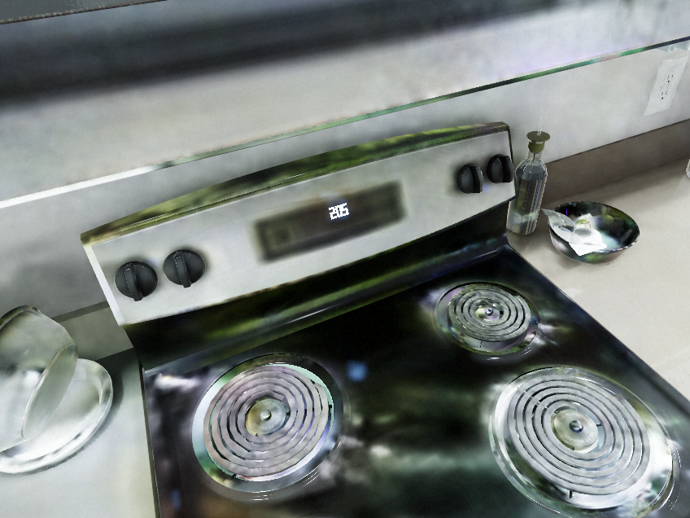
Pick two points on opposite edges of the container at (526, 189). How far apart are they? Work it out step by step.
Physical size: about 25.8 cm
Edges: (518, 234), (542, 115)
Size in pixels = sqrt((542 - 518)^2 + (234 - 115)^2) = 121 px
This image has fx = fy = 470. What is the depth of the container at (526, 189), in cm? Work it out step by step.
Depth = focal length * physical size / size in pixels = 470 * 25.8 / 121 = 100.2 cm
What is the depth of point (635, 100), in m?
1.069
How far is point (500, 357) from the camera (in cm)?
79.1
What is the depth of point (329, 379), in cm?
78.0
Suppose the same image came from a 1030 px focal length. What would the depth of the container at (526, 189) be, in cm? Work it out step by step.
Depth = focal length * physical size / size in pixels = 1030 * 25.8 / 121 = 219.6 cm
